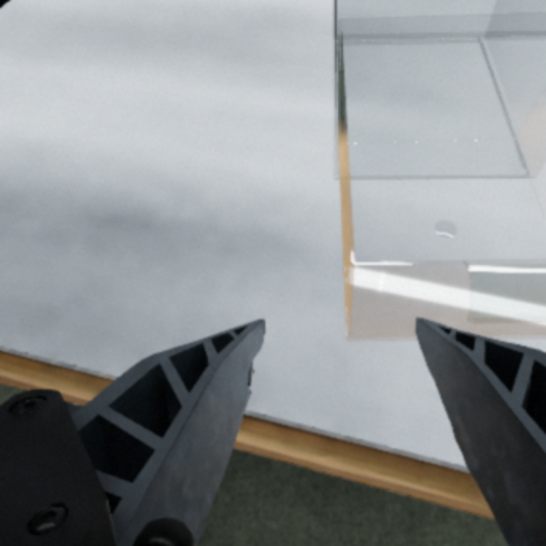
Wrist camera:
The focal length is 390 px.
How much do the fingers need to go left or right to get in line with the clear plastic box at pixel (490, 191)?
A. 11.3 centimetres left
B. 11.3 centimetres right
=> B
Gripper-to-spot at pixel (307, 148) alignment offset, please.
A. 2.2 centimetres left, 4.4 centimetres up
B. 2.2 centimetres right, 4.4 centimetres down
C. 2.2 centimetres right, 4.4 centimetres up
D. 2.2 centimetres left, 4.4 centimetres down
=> A
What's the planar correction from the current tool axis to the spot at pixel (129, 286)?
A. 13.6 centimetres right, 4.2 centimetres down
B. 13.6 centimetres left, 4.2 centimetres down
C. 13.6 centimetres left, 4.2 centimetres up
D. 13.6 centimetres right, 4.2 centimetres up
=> B
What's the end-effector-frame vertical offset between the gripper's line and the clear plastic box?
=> 1.5 centimetres up.
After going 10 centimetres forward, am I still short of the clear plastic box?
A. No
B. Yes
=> B
